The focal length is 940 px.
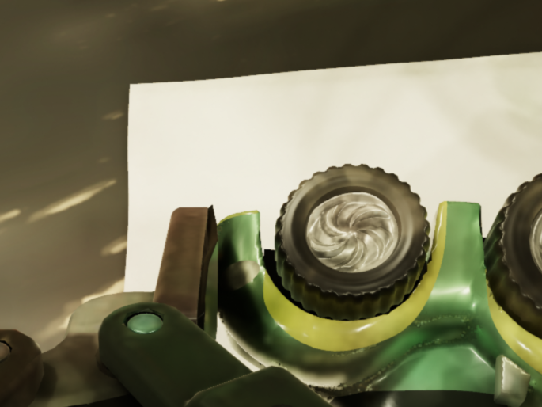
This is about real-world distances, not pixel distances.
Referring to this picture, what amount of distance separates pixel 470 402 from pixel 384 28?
17.0 cm

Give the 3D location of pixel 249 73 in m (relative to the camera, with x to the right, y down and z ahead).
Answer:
(-0.007, -0.041, 0.297)

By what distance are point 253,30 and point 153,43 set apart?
1.30 inches

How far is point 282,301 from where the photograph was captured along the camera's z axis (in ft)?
0.52

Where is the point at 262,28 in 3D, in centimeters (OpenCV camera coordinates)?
(-0.3, -5.8, 30.7)

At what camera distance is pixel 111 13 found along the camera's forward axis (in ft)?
1.03

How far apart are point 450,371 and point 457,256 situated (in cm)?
2.0

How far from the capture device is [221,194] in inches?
10.61

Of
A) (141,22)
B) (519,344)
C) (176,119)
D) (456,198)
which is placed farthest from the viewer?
(141,22)

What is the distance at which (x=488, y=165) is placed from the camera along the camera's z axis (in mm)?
268

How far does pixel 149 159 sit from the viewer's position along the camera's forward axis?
27.8 cm

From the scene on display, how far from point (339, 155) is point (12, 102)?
0.347 ft

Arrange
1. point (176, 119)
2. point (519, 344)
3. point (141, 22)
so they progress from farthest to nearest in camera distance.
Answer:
point (141, 22) > point (176, 119) > point (519, 344)

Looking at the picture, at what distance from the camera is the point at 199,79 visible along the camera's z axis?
0.973 ft

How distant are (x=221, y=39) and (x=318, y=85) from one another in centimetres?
3.9

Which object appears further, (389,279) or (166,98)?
(166,98)

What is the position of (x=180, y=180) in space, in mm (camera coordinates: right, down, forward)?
(-26, -7, 273)

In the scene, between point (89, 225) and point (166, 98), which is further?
point (166, 98)

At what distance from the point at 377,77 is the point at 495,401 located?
0.492ft

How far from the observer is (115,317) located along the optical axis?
0.393 feet

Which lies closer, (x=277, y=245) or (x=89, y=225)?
(x=277, y=245)

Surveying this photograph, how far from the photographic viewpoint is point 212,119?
28.5cm

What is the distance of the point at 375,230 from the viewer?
15.7 centimetres
